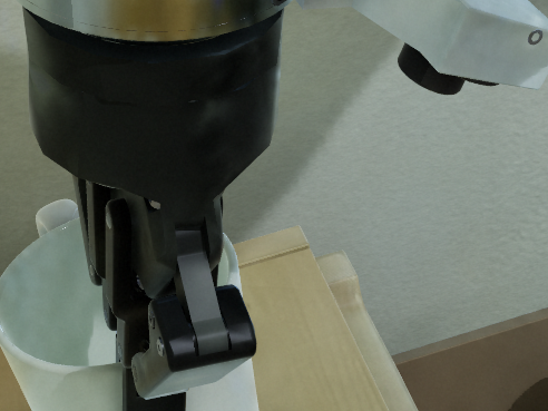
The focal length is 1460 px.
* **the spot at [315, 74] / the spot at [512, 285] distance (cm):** 23.7
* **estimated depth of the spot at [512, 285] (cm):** 101.1
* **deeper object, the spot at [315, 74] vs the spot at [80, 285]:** spot at [315, 74]
